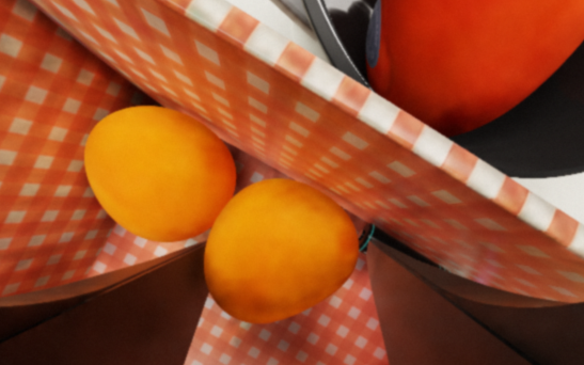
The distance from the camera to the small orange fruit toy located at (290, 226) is 0.100 metres.
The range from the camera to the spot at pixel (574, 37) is 0.064 metres.
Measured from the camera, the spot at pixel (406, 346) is 0.081 metres away.
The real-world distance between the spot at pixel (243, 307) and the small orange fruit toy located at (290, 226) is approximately 0.032 metres.
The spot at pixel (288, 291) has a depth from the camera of 0.101 metres.
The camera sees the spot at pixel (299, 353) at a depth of 0.149 metres.
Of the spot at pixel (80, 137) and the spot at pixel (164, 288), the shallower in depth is the spot at pixel (164, 288).
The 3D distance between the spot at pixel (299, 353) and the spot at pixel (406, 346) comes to 0.083 metres.
